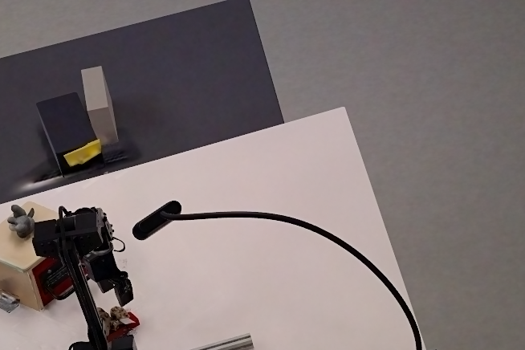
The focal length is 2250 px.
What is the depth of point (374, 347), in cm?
381.3
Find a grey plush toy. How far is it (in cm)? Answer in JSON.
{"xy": [23, 226], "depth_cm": 407.0}
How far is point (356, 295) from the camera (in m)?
3.936
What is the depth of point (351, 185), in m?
4.195
